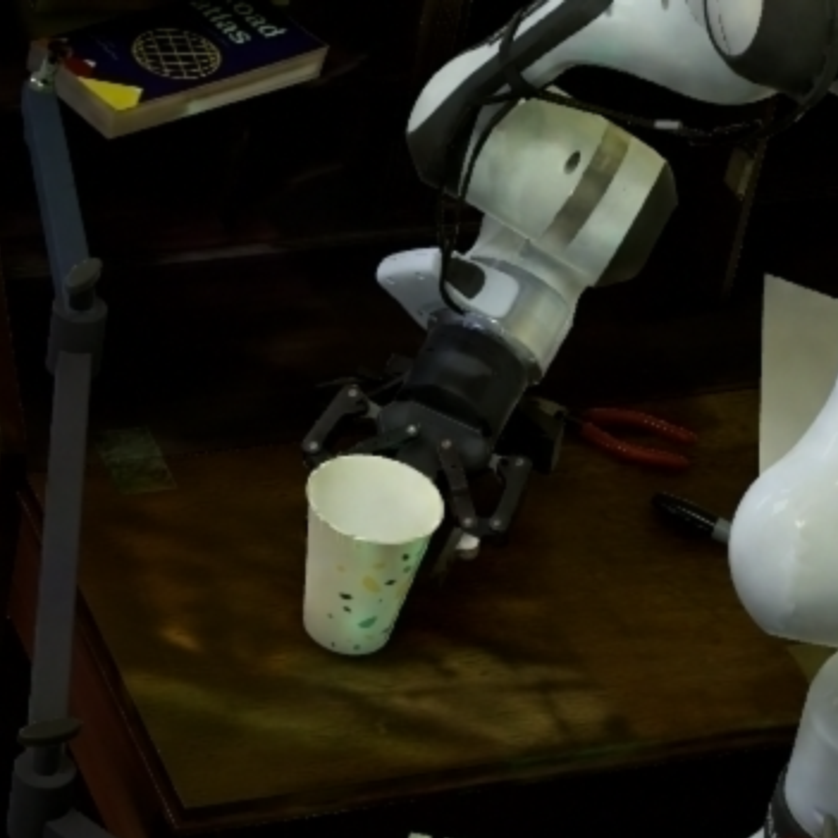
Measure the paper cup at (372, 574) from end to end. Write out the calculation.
Real size ≈ 12.9 cm
Opposite edges: (371, 651), (375, 456)
Size in pixels = √((375 − 371)² + (651 − 456)²) = 195 px
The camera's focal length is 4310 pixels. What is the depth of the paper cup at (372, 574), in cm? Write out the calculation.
Depth = focal length × real size ÷ size in pixels = 4310 × 12.9 ÷ 195 = 285.1 cm
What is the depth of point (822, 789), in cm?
253.3
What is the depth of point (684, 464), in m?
3.042
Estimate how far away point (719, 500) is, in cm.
302.9
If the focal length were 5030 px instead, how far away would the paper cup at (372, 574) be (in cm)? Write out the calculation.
Depth = focal length × real size ÷ size in pixels = 5030 × 12.9 ÷ 195 = 332.8 cm
